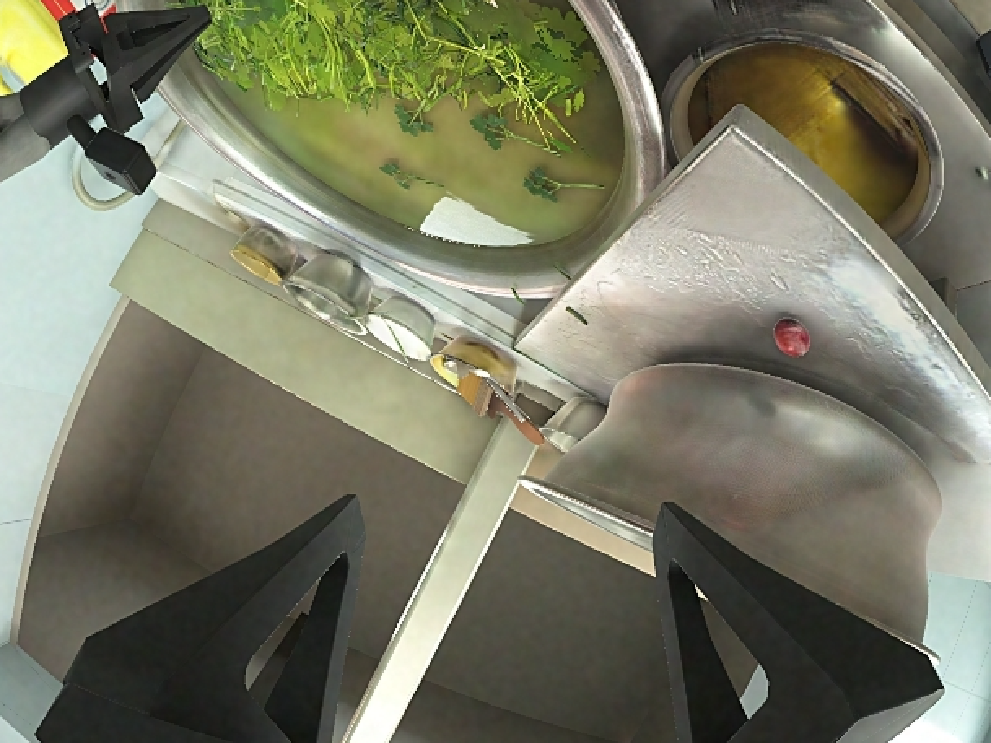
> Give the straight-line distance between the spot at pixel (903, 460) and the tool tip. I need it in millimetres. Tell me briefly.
Something like 380 mm.
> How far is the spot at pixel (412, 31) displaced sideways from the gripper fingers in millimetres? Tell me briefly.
Around 85 mm left.
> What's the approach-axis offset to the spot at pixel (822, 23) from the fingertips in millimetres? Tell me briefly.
Approx. 276 mm.
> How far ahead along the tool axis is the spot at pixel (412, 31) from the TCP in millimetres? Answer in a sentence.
It's 347 mm.
